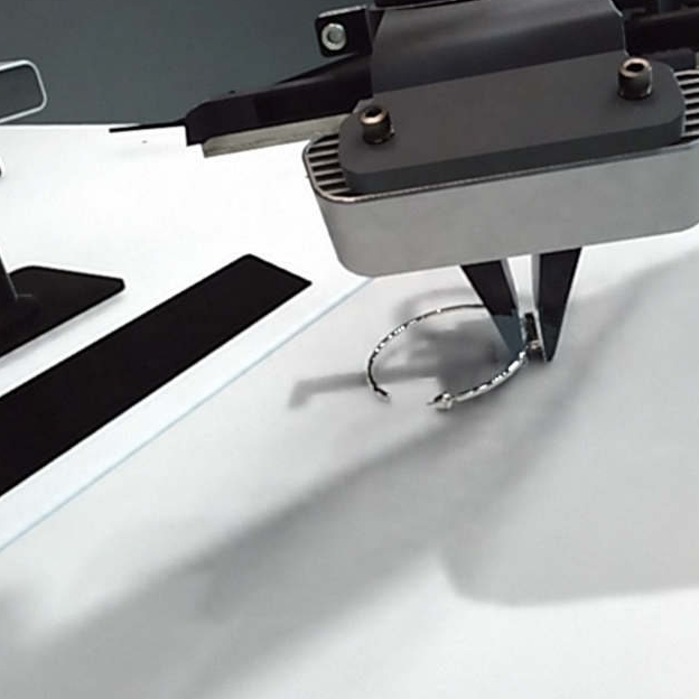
- depth at the spot at [99, 260]: 18 inches
- which nearer the spot at [627, 559] or the spot at [296, 205]: the spot at [627, 559]
- depth of the spot at [611, 603]: 7 inches
- the spot at [183, 185] distance from viewpoint: 22 inches
- camera-to-spot at [509, 658] distance: 7 inches
- depth at the spot at [571, 418]: 9 inches
